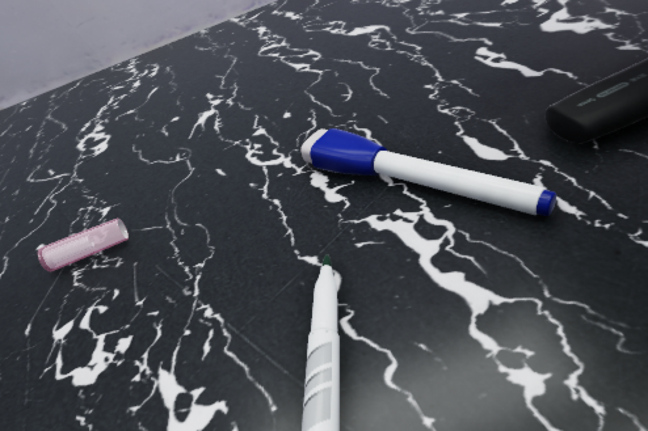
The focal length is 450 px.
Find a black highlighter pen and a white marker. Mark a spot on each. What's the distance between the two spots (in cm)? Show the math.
Black highlighter pen: at (647, 98), depth ≈ 17.9 cm
White marker: at (426, 173), depth ≈ 18.5 cm
Gap in the image plane ≈ 9.0 cm
Depth gap = 18.5 - 17.9 = 0.6 cm
Total distance = sqrt(gap in the image plane^2 + depth gap^2) = sqrt(9.0^2 + 0.6^2) = 9.0 cm
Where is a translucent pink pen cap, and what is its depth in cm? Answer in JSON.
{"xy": [55, 260], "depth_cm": 21.3}
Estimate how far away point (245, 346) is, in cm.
15.6
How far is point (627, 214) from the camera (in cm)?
15.5
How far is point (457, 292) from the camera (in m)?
0.149
